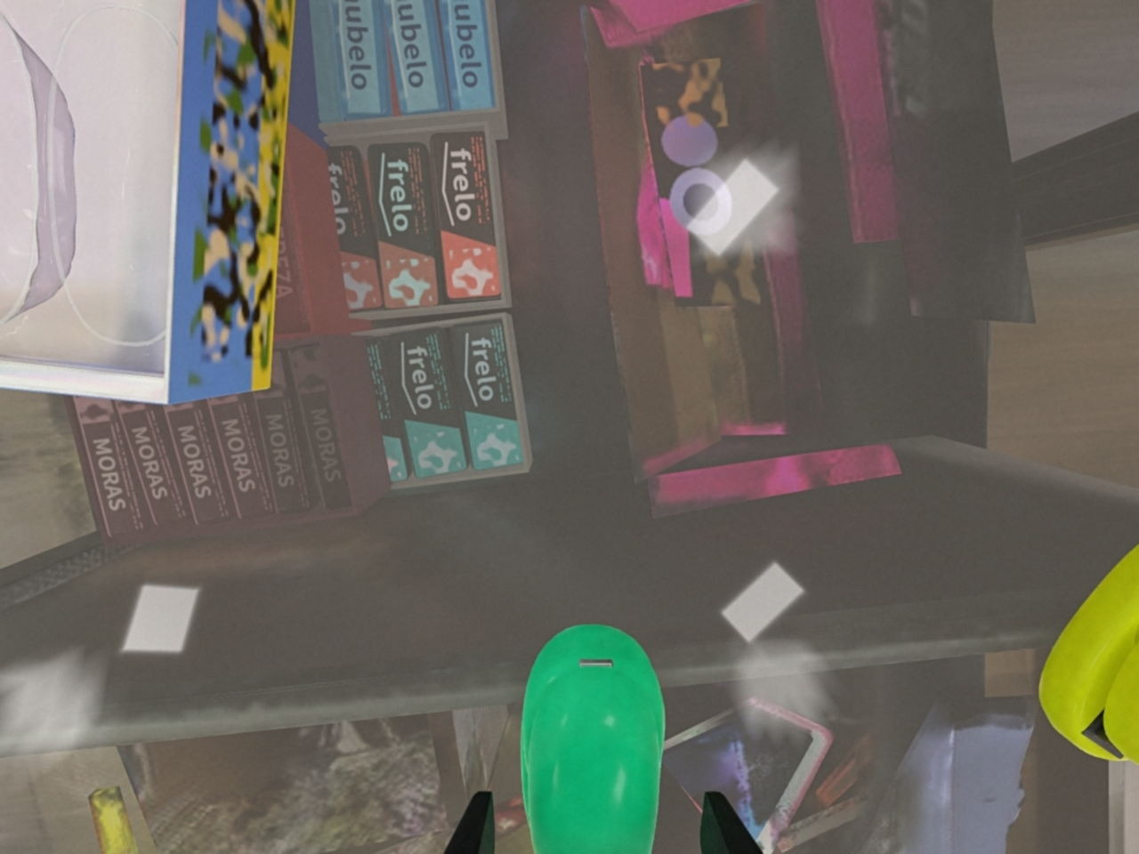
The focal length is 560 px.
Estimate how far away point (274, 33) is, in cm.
10.3
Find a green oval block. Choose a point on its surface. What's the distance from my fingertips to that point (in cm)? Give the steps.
Where the fingertips would meet: pixel (598, 810), depth ≈ 10.9 cm
Green oval block: pixel (605, 755), depth ≈ 10.4 cm
Ahead = object depth - fingertip depth = 10.4 - 10.9 = -0.5 cm
Right of the fingertips ≈ 0.1 cm
Down from the fingertips ≈ -1.4 cm
Total distance = sqrt(ahead^2 + right^2 + down^2) = sqrt((-0.5)^2 + 0.1^2 + (-1.4)^2) = 1.5 cm
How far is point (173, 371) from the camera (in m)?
0.088
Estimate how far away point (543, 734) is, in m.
0.107
